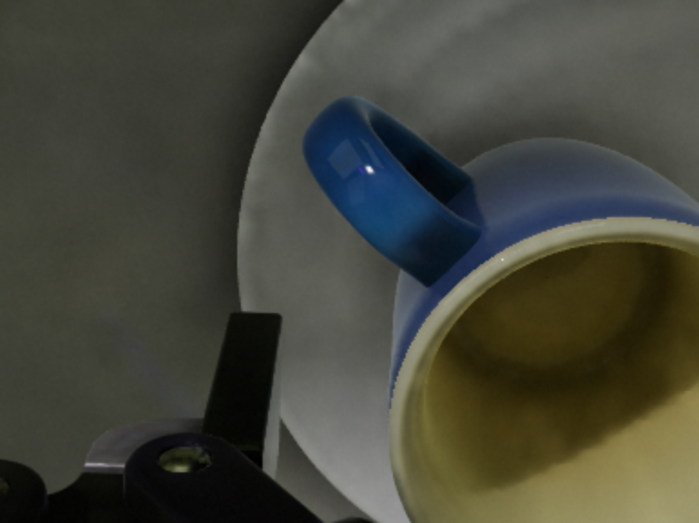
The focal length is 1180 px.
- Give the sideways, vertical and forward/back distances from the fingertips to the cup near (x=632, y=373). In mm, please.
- 21 millimetres to the right, 22 millimetres down, 38 millimetres forward
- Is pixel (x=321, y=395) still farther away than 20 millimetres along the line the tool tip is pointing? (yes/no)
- yes
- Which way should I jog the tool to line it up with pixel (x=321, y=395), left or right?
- left
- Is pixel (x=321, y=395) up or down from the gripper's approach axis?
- down
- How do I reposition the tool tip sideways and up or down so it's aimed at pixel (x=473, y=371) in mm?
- 8 millimetres to the left, 23 millimetres down
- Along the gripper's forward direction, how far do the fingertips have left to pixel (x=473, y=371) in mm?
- 40 millimetres
